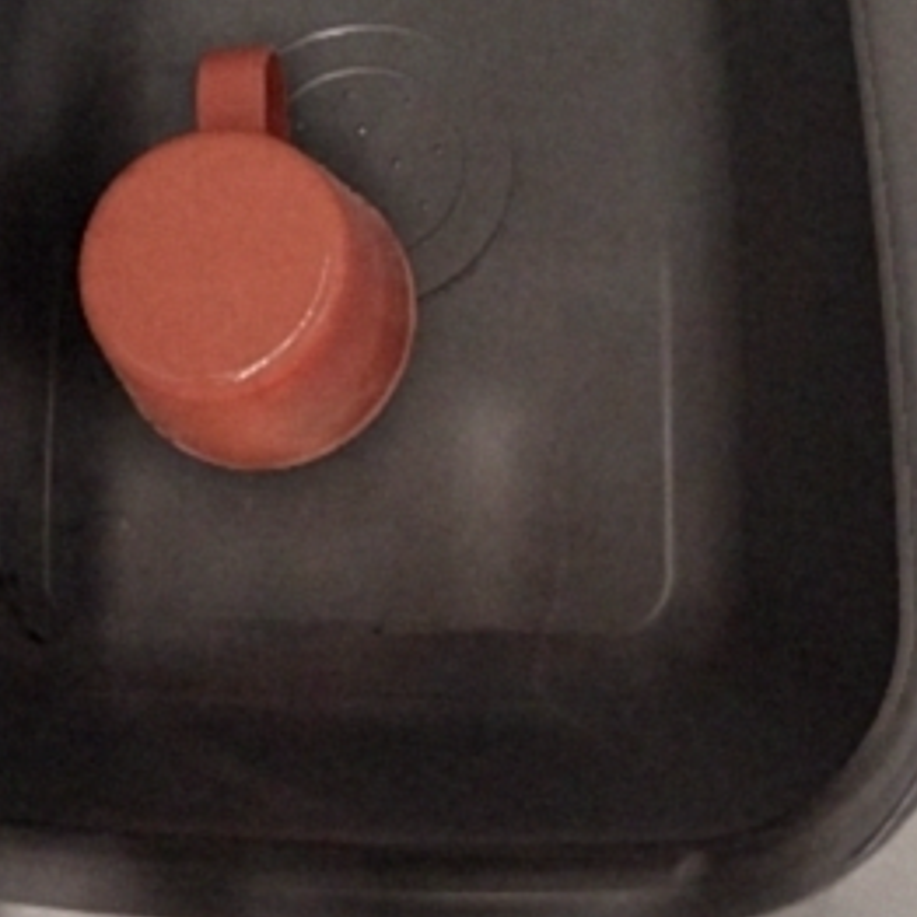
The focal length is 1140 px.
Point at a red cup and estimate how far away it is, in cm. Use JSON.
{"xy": [267, 316], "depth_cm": 16.7}
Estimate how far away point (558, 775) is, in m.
0.160
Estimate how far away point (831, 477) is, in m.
0.160
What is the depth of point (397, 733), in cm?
17.7
